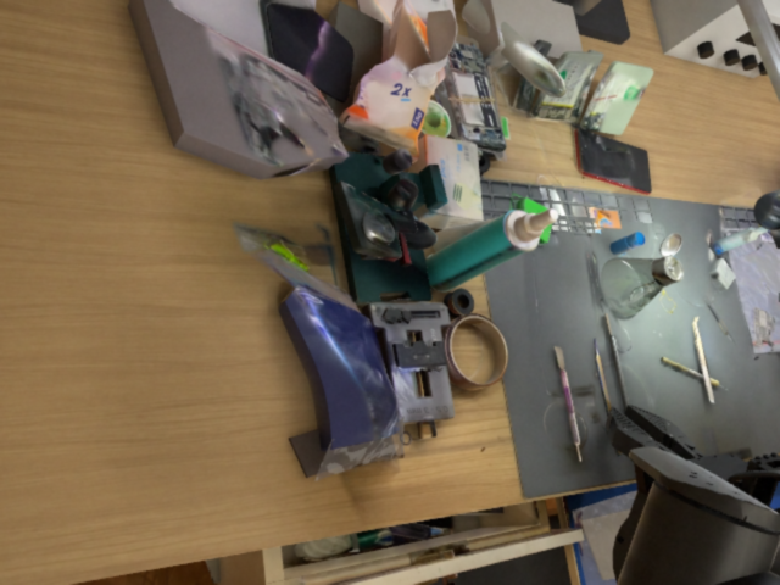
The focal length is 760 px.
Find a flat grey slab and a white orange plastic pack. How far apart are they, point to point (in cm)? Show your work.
Flat grey slab: at (268, 122), depth ~ 77.3 cm
White orange plastic pack: at (394, 87), depth ~ 82.5 cm
Offset across the image ~ 13.8 cm
Depth offset = 82.5 - 77.3 = 5.2 cm
Distance = sqrt(offset across the image**2 + depth offset**2) = sqrt(13.8**2 + 5.2**2) = 14.7 cm
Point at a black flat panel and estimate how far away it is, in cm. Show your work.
Location: (323, 43)
Edges: (266, 16), (351, 74)
Size in the image = sqrt((351 - 266)**2 + (74 - 16)**2) = 103 px
Real size ~ 11.0 cm
Depth = focal length * real size / size in the image = 760 * 11.0 / 103 = 81.2 cm
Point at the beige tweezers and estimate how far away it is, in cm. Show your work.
Location: (701, 358)
Edges: (694, 320), (711, 403)
Size in the image = sqrt((711 - 694)**2 + (403 - 320)**2) = 85 px
Real size ~ 12.0 cm
Depth = focal length * real size / size in the image = 760 * 12.0 / 85 = 107.3 cm
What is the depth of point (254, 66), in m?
0.779
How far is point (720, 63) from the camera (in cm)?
131.9
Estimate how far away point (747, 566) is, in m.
0.429
